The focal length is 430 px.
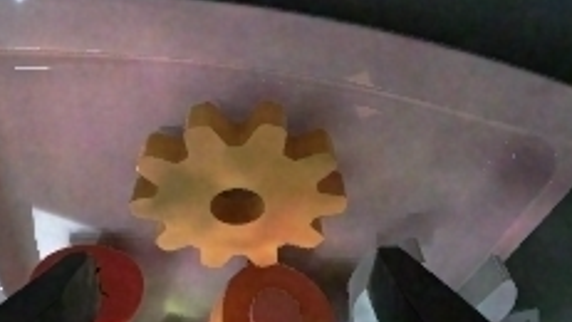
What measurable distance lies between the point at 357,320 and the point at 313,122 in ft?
0.218

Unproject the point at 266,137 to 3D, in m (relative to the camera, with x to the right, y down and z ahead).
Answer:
(-0.005, -0.005, 0.093)

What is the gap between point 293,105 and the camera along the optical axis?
10.0cm

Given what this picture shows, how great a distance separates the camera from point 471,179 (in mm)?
120

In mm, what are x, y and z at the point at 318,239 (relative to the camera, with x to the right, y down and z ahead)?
(8, 21, 119)

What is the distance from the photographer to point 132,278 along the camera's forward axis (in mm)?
124

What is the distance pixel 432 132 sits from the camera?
10.8 cm

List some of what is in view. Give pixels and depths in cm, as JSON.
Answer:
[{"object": "yellow orange gear", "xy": [184, 172], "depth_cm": 9.9}]

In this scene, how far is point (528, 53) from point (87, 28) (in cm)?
9.2

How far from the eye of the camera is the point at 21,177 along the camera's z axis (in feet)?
0.361

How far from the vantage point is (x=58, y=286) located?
3.04 inches

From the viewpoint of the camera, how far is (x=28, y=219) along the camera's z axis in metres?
0.122

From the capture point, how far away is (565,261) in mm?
155
